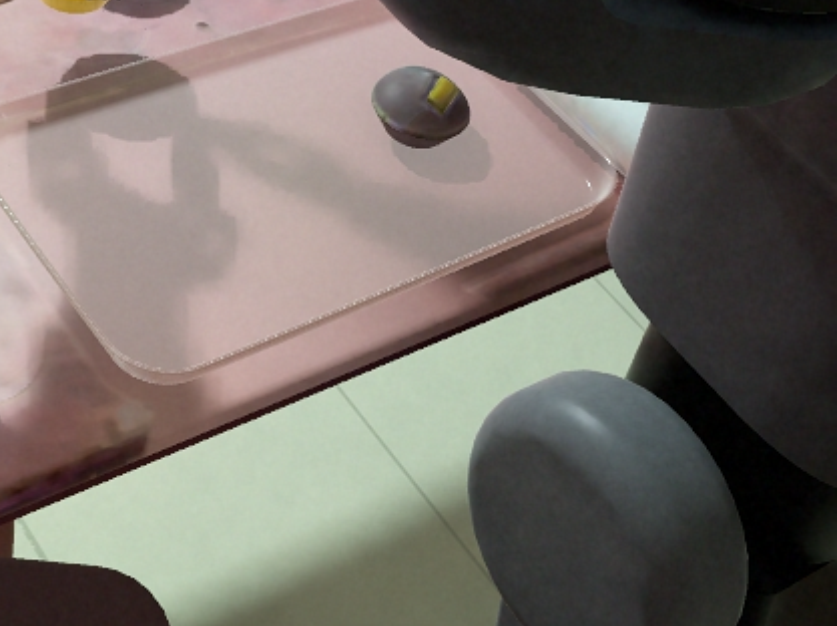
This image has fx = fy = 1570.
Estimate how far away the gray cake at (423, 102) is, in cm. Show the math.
Actual size ≈ 5.3 cm
Endpoints: (382, 124), (457, 86)
Size in pixels = √((457 - 382)² + (124 - 86)²) = 84 px
Depth = focal length · actual size / size in pixels = 1570 · 5.3 / 84 = 99.1 cm
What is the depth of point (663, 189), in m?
0.631
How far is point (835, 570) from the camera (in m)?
0.706
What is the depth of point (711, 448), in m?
0.695
